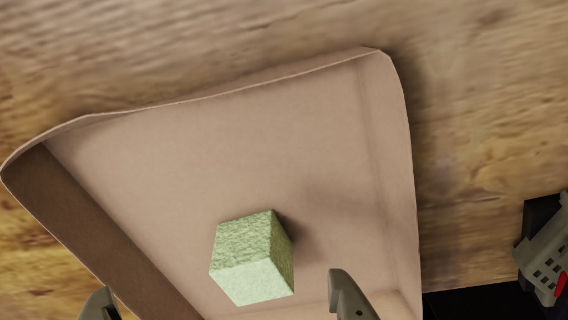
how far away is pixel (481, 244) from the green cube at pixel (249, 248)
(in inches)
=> 5.6 in
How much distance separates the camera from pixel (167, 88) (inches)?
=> 6.4 in
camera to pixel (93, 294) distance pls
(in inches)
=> 3.9 in
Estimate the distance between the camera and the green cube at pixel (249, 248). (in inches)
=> 7.4 in
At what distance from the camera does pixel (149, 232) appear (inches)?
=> 8.5 in
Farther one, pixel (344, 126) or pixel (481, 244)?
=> pixel (481, 244)
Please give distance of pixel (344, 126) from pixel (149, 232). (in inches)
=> 5.1 in
